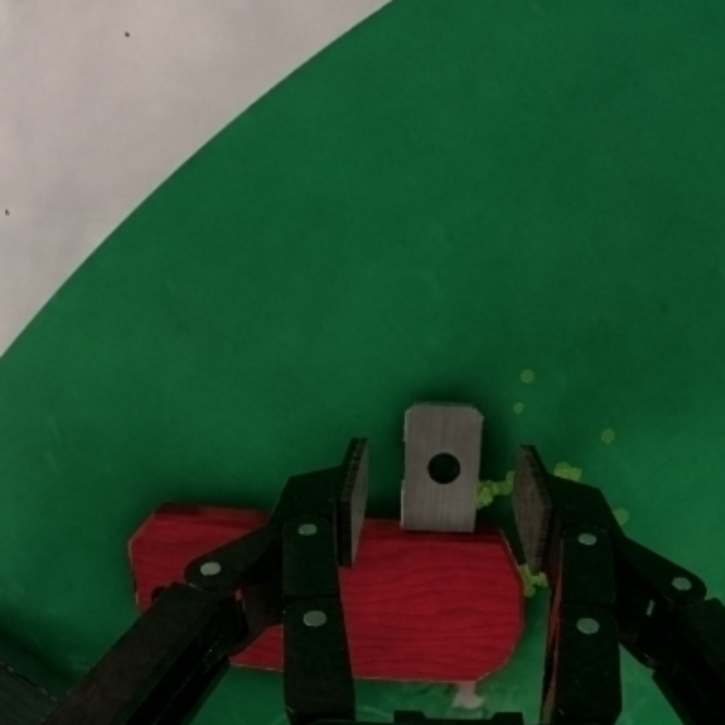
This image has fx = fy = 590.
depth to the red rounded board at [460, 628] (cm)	17.2
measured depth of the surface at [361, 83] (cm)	16.7
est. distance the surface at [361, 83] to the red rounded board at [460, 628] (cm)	17.1
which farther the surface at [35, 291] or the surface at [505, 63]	surface at [35, 291]
